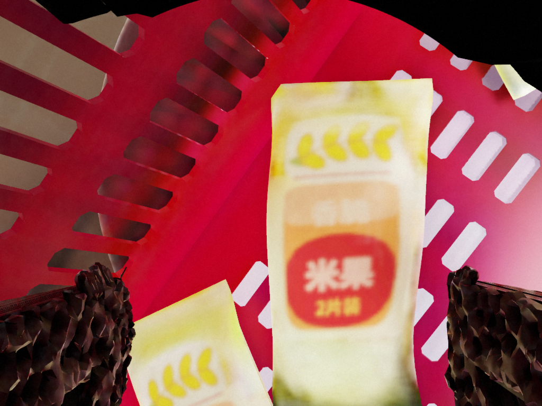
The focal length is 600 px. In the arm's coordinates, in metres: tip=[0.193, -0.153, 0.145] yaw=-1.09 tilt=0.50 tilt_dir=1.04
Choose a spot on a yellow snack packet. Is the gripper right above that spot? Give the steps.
Yellow snack packet: pixel (341, 240)
Spot straight below the gripper: (339, 290)
Error right in the picture ≈ 0.000 m
Error up in the picture ≈ 0.013 m
Picture right, in the arm's axes = (cos(yaw), sin(yaw)) = (cos(-1.09), sin(-1.09)) = (0.462, -0.887)
Picture up, in the arm's axes = (-sin(yaw), cos(yaw)) = (0.887, 0.462)
Move = error right × picture right + error up × picture up = 0.000 × (0.462, -0.887) + 0.013 × (0.887, 0.462) = (0.012, 0.006) m
Target = tip + move = (0.193, -0.153) + (0.012, 0.006) = (0.205, -0.147) m
Distance to move = √(0.012² + 0.006²) = 0.013 m
Lined up (within 0.02 m)? 0.013 < 0.02, so yes
